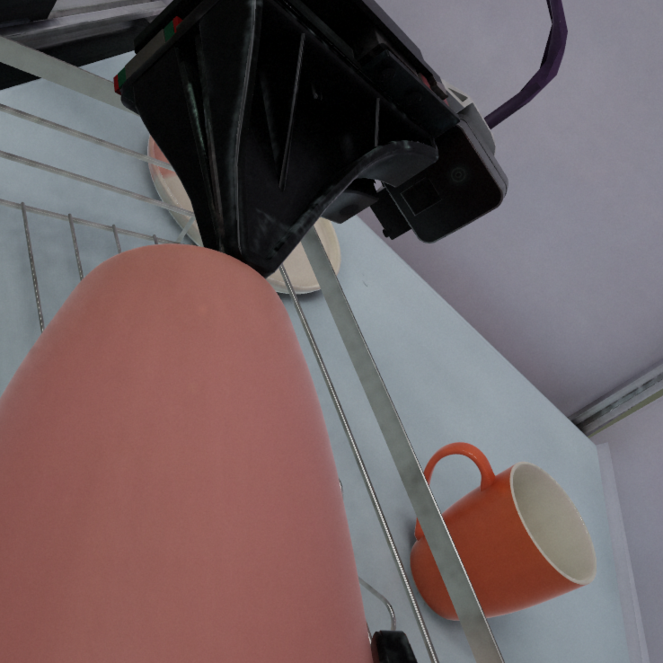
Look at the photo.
> ok so the silver wire dish rack located at (467, 610) and the spot at (254, 437), which one is further away from the camera in this shot
The silver wire dish rack located at (467, 610).
> Estimate the camera's range to the orange mug located at (514, 534). I need it in centimetres.
41.2 cm.
> Looking at this photo, is the spot at (36, 415) farther from the camera than the spot at (108, 25)?
No.
> Which is at less depth: the spot at (117, 550) or the spot at (236, 13)?
The spot at (117, 550).
